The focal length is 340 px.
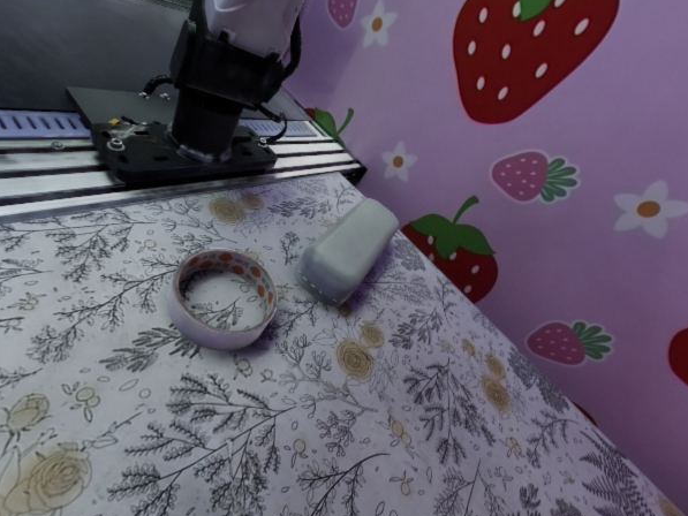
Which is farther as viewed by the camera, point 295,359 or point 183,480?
point 295,359

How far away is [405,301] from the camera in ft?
1.357

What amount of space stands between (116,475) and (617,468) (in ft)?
1.662

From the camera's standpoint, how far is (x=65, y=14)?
431 millimetres

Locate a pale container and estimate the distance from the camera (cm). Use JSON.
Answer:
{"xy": [365, 228], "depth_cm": 39.8}

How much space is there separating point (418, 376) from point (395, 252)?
18.1 centimetres

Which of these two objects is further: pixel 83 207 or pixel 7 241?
pixel 83 207

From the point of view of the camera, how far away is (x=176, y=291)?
231 mm

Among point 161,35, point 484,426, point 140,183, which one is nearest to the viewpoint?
point 140,183

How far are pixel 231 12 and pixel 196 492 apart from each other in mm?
310

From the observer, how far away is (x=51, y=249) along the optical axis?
8.90 inches

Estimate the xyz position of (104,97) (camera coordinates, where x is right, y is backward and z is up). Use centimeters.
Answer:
(-26.7, -34.5, 17.9)

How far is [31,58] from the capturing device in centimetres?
33.9

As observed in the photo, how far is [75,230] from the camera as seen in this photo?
24.5 cm

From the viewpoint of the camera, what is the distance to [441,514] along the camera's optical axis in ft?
0.862

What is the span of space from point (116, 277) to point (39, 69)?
291 mm

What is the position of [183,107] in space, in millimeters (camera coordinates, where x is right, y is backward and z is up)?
(-156, -310, 146)

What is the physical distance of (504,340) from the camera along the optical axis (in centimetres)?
47.2
